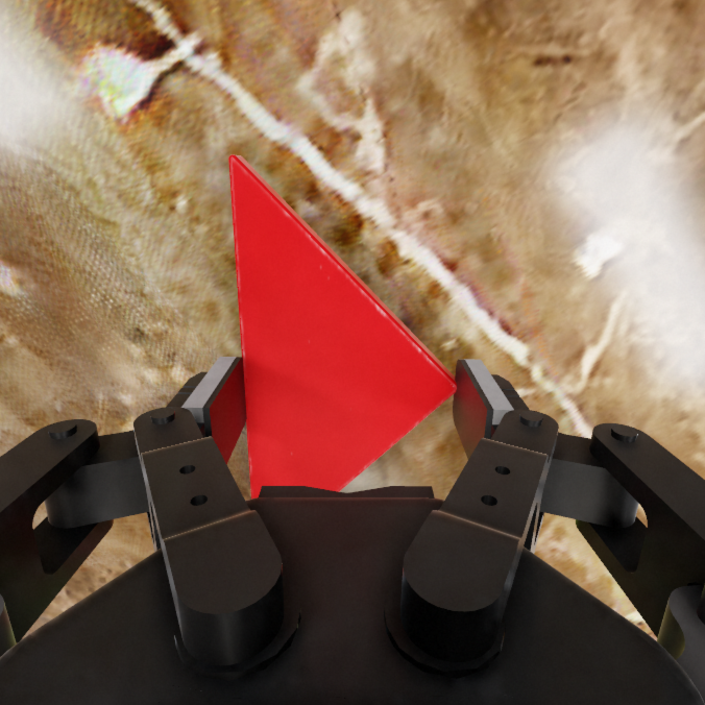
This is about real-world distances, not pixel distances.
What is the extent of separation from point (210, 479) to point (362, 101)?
0.121 metres

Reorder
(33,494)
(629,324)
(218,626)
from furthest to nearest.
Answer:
1. (629,324)
2. (33,494)
3. (218,626)

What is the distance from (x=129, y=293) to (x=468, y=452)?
12.4 cm

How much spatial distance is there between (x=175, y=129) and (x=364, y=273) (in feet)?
0.243

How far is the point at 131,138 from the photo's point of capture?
150 mm

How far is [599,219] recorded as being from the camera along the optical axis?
15.6 cm

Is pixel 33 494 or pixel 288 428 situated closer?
pixel 33 494

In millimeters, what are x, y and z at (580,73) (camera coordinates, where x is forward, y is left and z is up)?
(141, -70, 86)

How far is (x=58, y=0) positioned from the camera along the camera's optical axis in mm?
137

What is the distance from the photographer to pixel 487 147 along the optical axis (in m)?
0.149

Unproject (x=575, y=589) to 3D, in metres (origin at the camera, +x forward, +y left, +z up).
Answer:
(0.065, -0.031, -0.032)

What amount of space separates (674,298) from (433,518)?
15.0cm

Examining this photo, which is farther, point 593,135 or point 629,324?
point 629,324

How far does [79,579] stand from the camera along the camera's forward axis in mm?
212

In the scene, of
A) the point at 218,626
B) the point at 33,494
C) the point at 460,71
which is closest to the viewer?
the point at 218,626

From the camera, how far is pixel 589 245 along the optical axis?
15.9 cm

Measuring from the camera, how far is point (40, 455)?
0.308 feet

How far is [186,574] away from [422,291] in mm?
126

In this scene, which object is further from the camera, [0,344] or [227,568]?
[0,344]

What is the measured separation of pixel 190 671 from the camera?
5.5cm

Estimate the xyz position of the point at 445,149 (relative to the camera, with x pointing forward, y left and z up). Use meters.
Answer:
(0.149, -0.030, 0.065)

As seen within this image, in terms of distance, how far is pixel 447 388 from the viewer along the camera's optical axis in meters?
0.150

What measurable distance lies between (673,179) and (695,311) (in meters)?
0.048
